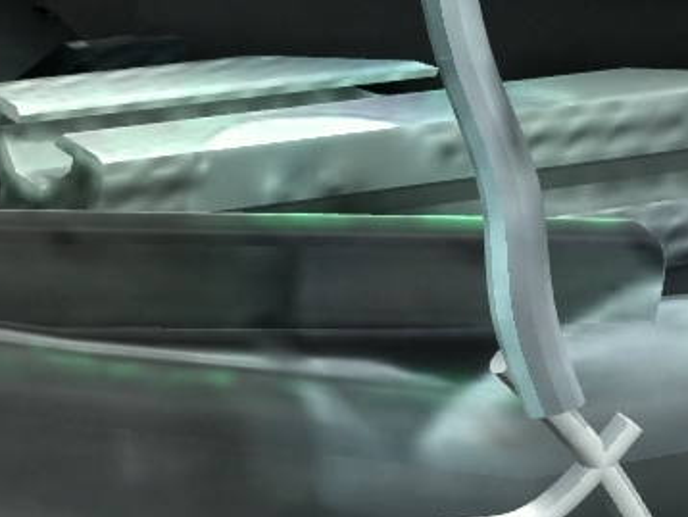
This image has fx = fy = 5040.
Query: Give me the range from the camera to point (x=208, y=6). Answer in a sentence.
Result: The camera is separated from point (x=208, y=6) by 620 millimeters.
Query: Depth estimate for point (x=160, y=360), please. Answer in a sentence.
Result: The distance from the camera to point (x=160, y=360) is 535 millimeters.
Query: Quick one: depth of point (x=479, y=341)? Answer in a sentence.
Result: Along the camera's viewing axis, point (x=479, y=341) is 559 millimeters out.
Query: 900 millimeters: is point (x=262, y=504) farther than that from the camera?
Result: no
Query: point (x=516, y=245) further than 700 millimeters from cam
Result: no
